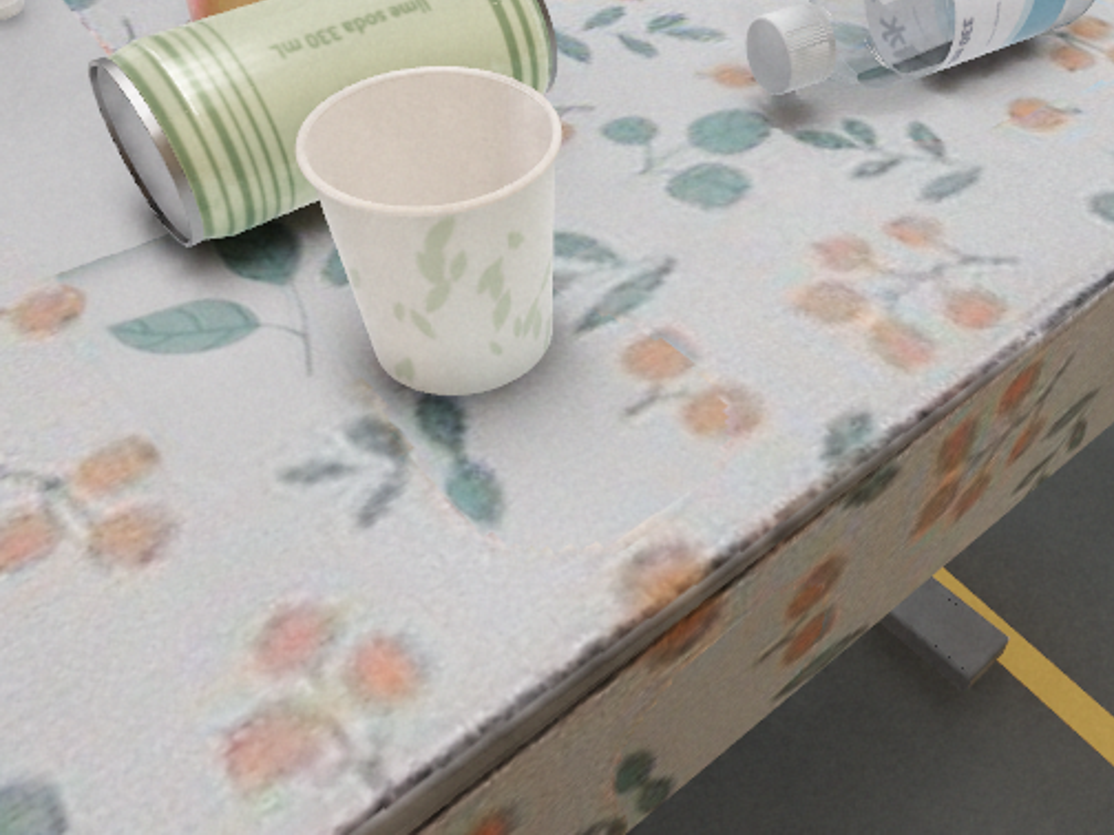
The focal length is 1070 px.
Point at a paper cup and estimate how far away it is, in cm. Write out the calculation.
Location: (485, 149)
Edges: (428, 66), (428, 392)
Span in pixels = 392 - 66 = 326 px
Physical span ≈ 9.5 cm
Depth = focal length × physical span / span in pixels = 1070 × 9.5 / 326 = 31.2 cm
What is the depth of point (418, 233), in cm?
27.0
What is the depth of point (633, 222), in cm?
38.2
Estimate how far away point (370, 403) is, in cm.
31.6
